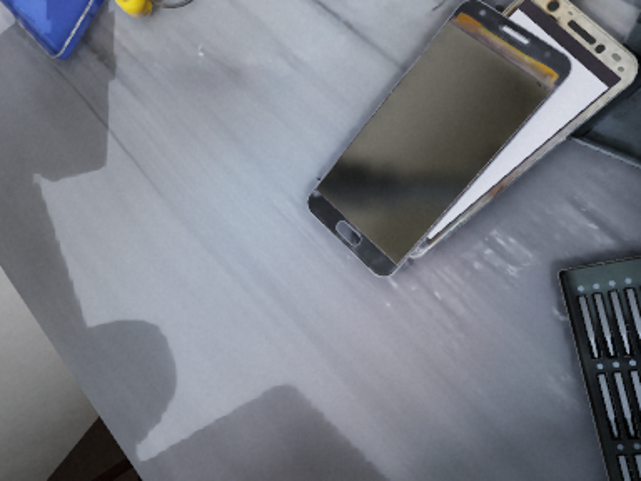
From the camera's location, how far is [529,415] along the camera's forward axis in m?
0.26

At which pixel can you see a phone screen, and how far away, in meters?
[483, 99], 0.258 meters

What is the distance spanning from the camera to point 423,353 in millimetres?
276

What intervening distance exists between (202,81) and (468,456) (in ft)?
0.90

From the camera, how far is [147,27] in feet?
1.18

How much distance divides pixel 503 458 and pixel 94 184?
31.8cm

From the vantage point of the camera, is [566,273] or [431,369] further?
[431,369]

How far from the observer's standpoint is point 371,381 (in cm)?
28.6

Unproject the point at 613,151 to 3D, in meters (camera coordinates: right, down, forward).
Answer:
(0.135, -0.041, 0.242)

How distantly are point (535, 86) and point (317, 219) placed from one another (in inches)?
5.07

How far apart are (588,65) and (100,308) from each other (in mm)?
333

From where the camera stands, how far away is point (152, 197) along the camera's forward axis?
13.84 inches

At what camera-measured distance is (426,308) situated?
276 millimetres

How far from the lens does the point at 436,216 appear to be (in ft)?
0.87

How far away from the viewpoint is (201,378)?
0.33 meters

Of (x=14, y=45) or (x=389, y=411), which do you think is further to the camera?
(x=14, y=45)

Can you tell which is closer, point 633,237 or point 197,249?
point 633,237

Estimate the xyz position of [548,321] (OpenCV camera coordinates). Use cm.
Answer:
(11.1, 3.9, 25.3)
